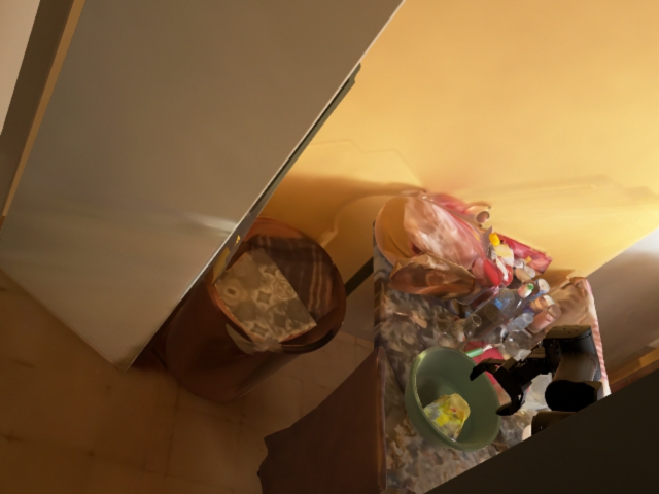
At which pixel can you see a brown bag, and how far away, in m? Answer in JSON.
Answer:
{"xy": [410, 272], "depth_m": 2.167}

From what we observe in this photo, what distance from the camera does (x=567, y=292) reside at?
2.544 metres

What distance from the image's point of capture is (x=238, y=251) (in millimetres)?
2377

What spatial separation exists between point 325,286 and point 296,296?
0.447ft

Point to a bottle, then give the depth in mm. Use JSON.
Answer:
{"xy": [497, 306], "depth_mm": 2110}

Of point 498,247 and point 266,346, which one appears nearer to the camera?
point 266,346

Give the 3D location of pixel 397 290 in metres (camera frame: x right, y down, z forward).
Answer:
(0.203, 0.130, 2.170)

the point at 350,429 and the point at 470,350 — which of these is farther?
the point at 470,350

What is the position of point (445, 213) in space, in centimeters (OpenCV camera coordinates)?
(36.5, -10.5, 230.5)

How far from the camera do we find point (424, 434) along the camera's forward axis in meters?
1.895

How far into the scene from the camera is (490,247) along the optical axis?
2348 millimetres

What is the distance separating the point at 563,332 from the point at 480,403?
18.81 inches

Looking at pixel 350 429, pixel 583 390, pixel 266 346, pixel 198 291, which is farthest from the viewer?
pixel 198 291

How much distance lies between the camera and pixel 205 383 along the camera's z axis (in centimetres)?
237.5

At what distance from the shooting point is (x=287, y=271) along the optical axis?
7.643ft

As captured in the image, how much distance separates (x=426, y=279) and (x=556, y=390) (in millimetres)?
759

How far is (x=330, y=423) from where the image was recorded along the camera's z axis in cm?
197.2

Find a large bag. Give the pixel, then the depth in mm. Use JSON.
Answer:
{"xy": [394, 221], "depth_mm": 2156}

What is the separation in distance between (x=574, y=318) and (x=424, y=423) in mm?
868

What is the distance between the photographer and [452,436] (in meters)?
1.908
